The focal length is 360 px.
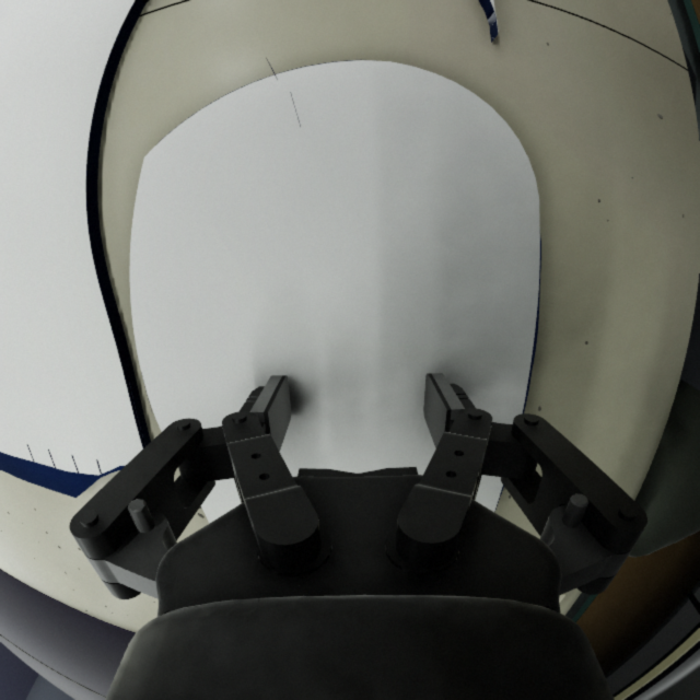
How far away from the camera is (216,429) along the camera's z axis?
11.4 centimetres

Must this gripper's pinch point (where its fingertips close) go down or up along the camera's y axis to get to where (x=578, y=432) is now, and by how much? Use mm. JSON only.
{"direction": "down", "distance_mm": 27}

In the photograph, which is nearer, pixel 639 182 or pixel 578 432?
pixel 639 182

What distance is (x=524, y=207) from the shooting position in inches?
5.06

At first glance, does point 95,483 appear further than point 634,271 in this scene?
Yes

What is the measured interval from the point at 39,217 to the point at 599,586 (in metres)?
0.266

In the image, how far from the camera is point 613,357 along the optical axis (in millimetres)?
157

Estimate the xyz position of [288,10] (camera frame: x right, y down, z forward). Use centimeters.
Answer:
(-2.8, -15.2, 10.6)

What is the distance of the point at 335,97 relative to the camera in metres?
0.116

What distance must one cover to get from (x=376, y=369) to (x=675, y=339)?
0.187 m

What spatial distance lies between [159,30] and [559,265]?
0.227m

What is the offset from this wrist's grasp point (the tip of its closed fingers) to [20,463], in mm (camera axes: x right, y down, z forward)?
(-256, 66, 24)

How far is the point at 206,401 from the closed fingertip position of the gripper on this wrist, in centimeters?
7.2

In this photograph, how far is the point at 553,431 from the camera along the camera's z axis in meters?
0.097

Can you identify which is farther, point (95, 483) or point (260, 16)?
point (95, 483)

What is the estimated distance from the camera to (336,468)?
16.9 cm

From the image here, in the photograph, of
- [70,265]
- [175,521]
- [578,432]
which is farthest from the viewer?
[578,432]

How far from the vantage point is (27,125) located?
0.353ft

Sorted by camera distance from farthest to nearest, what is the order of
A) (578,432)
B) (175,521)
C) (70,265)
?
(578,432), (70,265), (175,521)

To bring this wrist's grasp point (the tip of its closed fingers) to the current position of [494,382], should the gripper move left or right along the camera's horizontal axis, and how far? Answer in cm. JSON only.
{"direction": "right", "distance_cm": 6.4}

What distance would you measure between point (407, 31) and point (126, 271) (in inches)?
6.74

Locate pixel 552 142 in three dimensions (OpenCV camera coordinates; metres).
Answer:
(0.092, -0.094, 0.124)

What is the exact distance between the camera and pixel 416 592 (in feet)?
0.169

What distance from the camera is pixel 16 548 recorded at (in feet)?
0.791

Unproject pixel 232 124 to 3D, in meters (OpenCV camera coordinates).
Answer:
(-0.048, -0.092, 0.119)

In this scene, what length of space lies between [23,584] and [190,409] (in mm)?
514

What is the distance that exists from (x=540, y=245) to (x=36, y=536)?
0.472 metres
